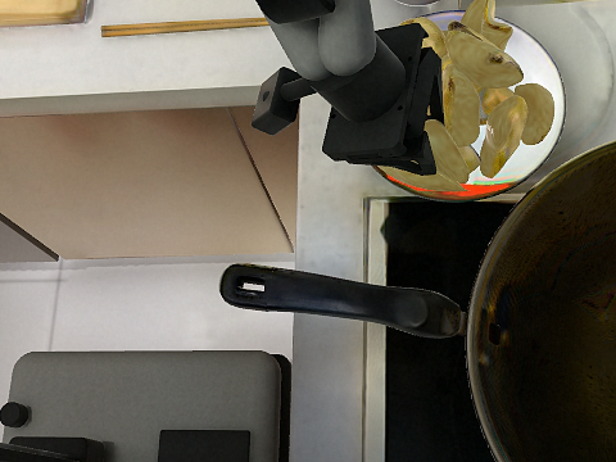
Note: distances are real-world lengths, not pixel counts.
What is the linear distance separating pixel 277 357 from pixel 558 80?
0.808 meters

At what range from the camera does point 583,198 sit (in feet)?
2.020

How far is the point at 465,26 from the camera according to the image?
771mm

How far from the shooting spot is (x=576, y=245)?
24.97 inches

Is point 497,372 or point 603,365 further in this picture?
point 603,365

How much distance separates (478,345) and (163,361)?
0.884 meters

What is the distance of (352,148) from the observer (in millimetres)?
574

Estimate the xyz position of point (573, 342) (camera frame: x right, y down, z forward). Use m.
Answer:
(0.207, 0.087, 0.630)

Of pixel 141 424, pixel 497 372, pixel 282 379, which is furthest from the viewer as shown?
pixel 282 379

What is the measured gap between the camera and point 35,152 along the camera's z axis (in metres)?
1.095

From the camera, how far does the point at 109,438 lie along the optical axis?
1.321m

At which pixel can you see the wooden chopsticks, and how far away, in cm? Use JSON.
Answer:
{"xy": [171, 23], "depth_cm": 87.3}

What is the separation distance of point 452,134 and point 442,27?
0.157 meters

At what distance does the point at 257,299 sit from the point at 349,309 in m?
0.064

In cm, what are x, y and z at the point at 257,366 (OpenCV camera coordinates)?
(-8.4, 22.4, 133.0)

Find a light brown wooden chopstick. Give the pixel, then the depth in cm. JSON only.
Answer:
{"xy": [140, 30], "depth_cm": 87.5}

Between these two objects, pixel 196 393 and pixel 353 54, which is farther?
pixel 196 393

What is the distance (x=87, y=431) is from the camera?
1330mm

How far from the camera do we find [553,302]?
632mm
